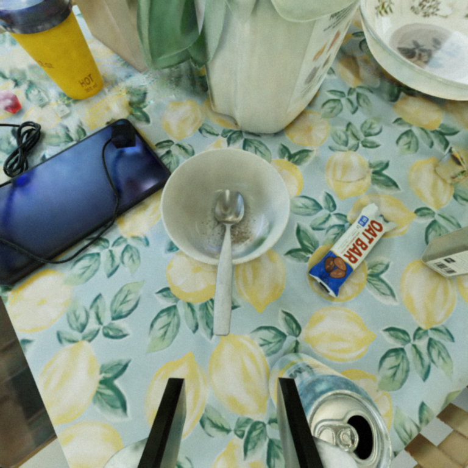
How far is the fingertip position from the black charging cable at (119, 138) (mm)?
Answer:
approximately 352mm
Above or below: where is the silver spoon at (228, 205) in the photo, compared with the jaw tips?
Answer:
above
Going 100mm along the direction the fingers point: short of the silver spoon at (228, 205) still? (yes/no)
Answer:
yes
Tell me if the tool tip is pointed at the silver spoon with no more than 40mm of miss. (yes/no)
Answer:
no
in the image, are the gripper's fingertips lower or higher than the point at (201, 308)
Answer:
lower
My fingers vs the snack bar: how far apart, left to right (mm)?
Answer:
right 156mm
